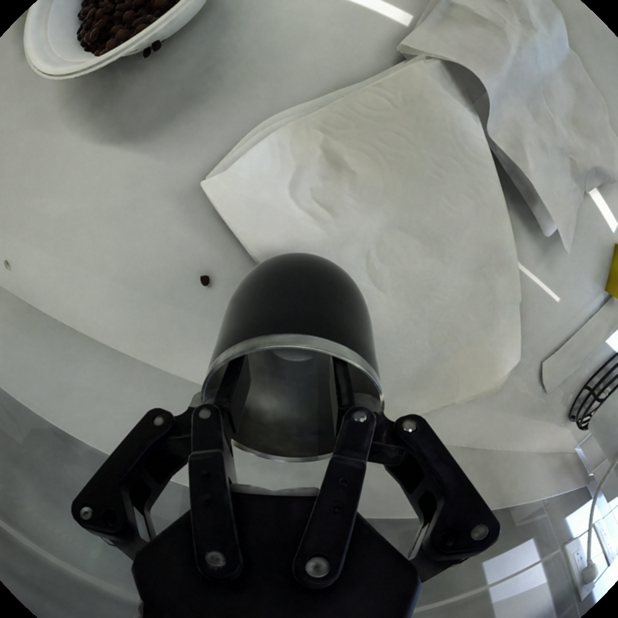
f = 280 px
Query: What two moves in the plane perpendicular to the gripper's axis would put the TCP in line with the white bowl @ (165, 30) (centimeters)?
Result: left by 7.3, up by 19.0
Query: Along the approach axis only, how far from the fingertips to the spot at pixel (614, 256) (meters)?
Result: 0.075
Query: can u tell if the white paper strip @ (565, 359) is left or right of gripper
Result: right
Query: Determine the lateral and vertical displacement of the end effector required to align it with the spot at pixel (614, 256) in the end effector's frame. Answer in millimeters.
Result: right by 355, up by 58
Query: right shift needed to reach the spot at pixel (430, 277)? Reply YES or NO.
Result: YES
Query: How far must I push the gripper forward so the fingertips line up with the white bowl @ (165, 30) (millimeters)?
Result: 46
